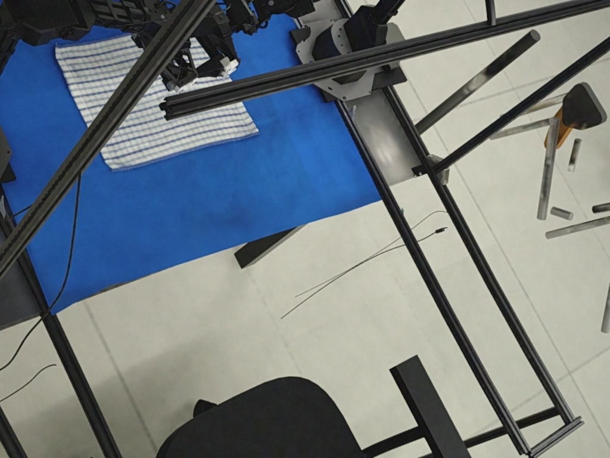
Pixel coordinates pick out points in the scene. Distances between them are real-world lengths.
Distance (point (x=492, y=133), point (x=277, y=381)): 0.7 meters
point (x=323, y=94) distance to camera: 2.3 meters
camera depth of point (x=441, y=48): 1.4 meters
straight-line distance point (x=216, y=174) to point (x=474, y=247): 0.7 meters
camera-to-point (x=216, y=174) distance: 2.1 meters
